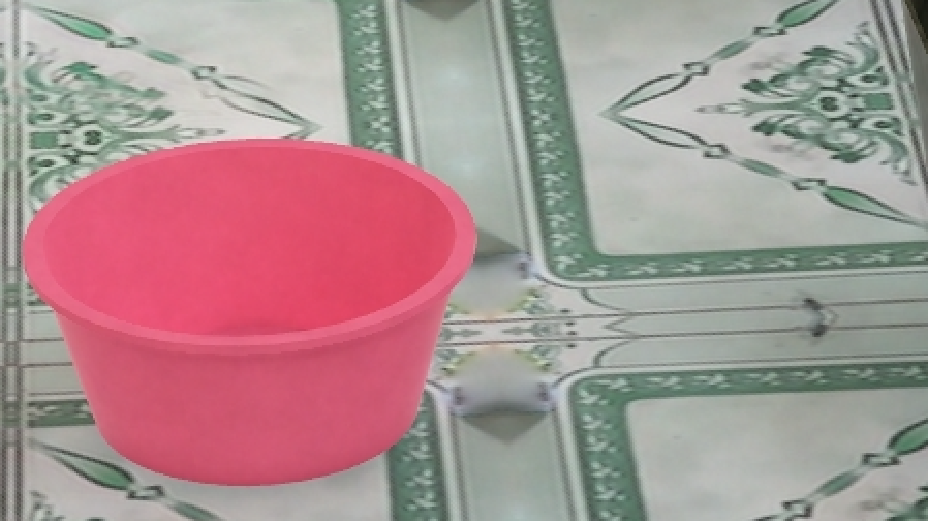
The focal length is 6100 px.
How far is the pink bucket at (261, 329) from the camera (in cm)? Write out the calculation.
Actual span: about 23.7 cm
Edge pixels: (54, 312), (446, 312)
Apparent span = 446 - 54 = 392 px
Distance = focal length * actual span / apparent span = 6100 * 23.7 / 392 = 368.8 cm
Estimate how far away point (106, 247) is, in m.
3.792
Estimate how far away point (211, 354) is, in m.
3.598
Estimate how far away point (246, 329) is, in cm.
383.9
